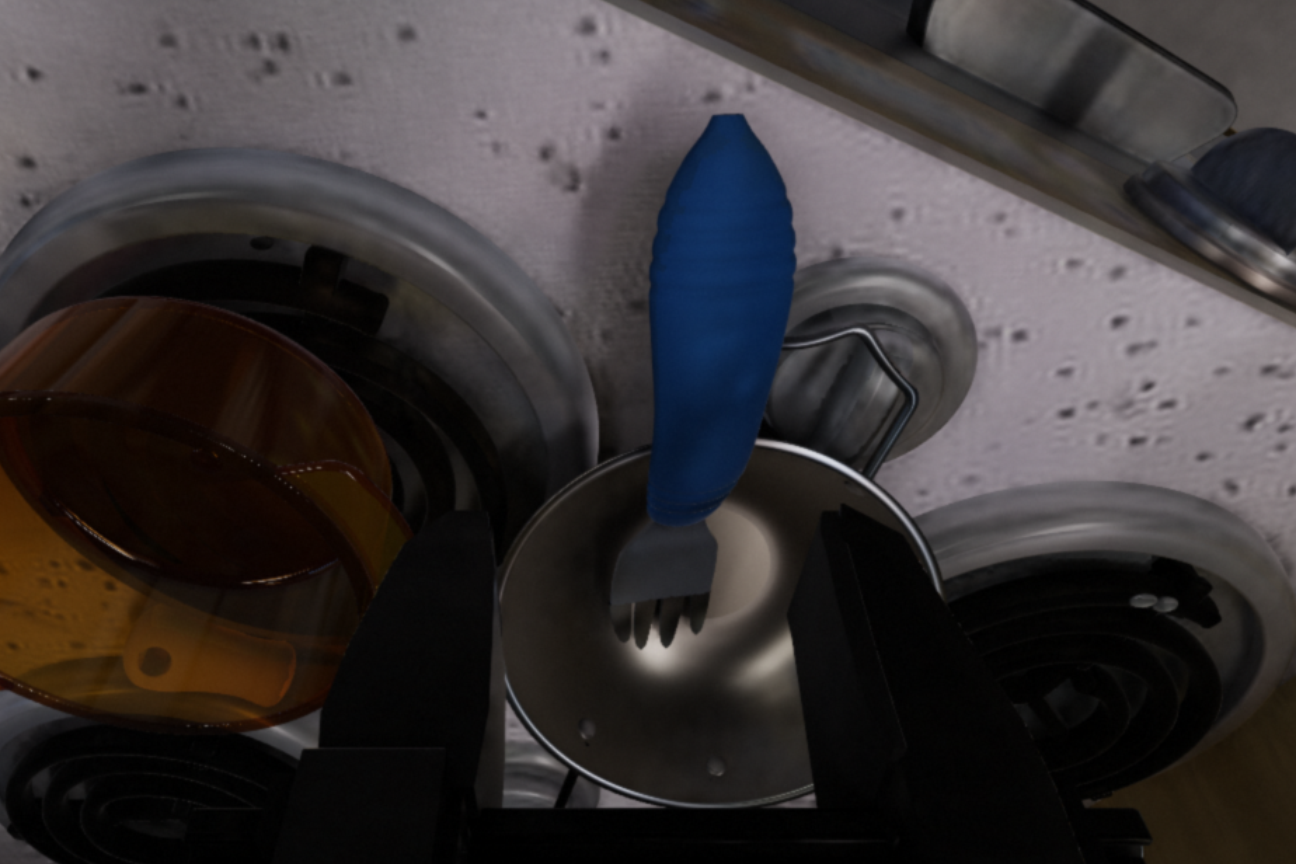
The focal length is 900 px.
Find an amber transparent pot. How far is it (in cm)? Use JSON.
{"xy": [173, 519], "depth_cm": 19.7}
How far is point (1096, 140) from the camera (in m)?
0.29
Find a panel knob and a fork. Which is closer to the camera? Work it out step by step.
Panel knob: pixel (1240, 205), depth ≈ 23.3 cm
Fork: pixel (741, 239), depth ≈ 13.8 cm
Comparison: 13.8 < 23.3
Closer to the camera: fork
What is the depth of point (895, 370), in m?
0.17
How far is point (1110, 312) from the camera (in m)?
0.18
